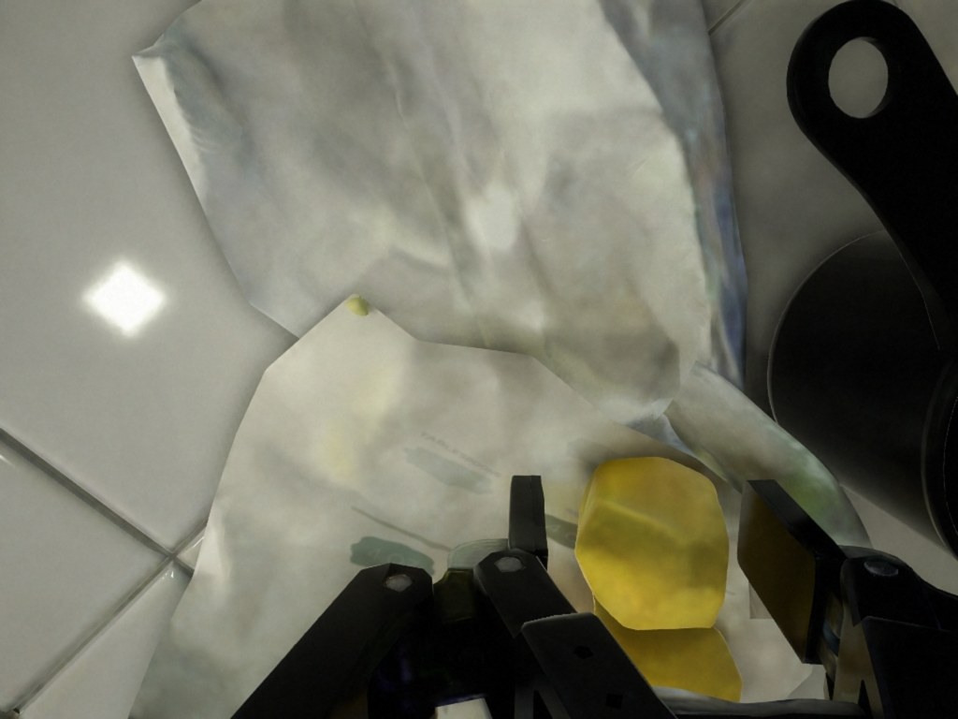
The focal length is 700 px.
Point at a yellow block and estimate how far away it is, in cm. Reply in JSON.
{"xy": [665, 538], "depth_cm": 14.5}
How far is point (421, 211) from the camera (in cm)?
15.7
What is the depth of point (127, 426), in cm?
15.9
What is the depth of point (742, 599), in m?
0.200
